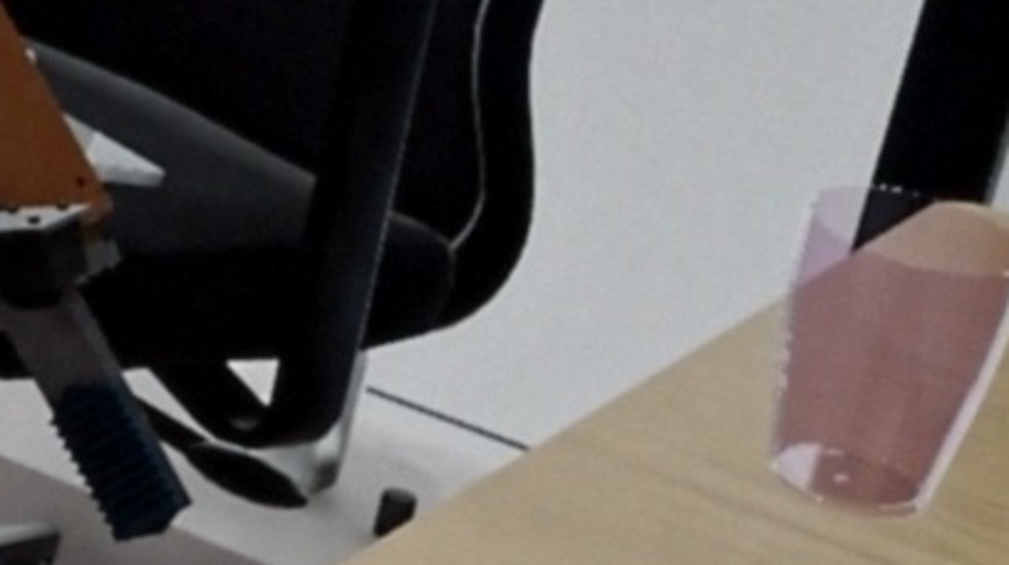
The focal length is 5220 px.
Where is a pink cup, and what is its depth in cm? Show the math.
Pixel: (925, 286)
Edges: (848, 515), (928, 196)
Size in the image = √((928 - 848)² + (515 - 196)²) = 329 px
Actual size ≈ 11.3 cm
Depth = focal length · actual size / size in the image = 5220 · 11.3 / 329 = 179.3 cm
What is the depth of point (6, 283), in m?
1.41
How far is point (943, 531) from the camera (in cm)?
172.8
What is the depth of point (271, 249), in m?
2.67
